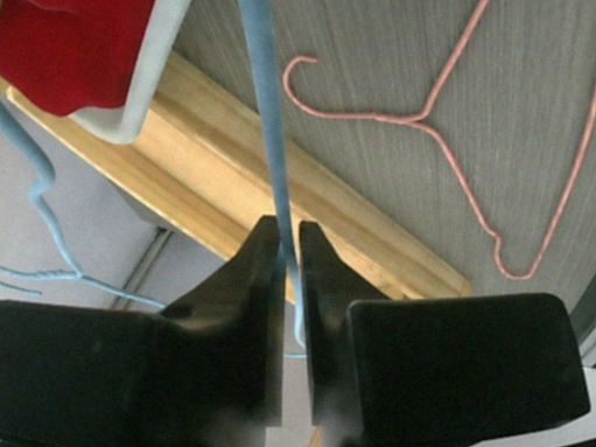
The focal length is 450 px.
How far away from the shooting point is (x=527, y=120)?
26.7cm

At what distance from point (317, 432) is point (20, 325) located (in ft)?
1.698

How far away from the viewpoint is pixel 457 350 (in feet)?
0.113

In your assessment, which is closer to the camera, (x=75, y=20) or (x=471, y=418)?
(x=471, y=418)

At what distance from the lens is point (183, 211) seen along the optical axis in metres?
0.569

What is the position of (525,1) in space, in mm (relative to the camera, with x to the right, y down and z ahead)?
(121, -118, 200)

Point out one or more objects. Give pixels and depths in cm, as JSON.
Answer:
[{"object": "white basket", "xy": [146, 79], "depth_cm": 22.8}]

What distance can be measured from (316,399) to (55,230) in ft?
0.299

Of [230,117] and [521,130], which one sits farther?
[230,117]

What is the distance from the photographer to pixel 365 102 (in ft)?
1.059

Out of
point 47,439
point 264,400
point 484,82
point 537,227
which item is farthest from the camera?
point 537,227

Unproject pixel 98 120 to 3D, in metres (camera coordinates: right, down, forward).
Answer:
(-0.150, -0.074, 0.310)

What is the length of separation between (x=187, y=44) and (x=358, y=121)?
6.23 inches

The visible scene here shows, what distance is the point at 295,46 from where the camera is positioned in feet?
1.001

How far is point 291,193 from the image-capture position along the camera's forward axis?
15.31 inches

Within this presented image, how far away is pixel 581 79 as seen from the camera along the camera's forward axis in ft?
0.725

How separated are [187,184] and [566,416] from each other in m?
0.575

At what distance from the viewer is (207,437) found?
52 millimetres
